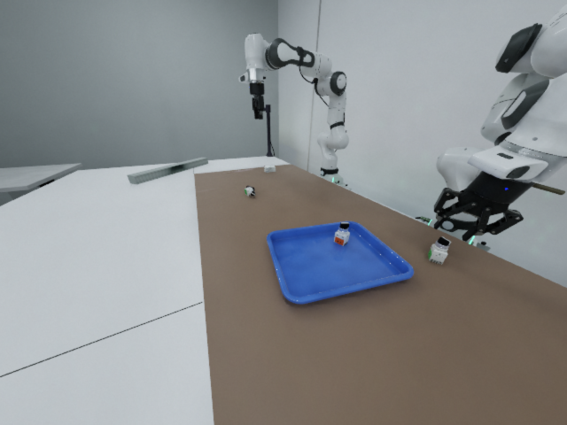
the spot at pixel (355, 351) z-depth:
0.304 m.
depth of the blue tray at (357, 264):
0.486 m.
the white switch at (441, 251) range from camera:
0.478 m.
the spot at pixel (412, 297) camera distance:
0.398 m.
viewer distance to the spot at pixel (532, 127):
0.301 m.
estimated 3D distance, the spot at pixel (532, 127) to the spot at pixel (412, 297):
0.369 m.
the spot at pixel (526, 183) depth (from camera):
0.331 m.
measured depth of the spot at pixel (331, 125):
1.179 m.
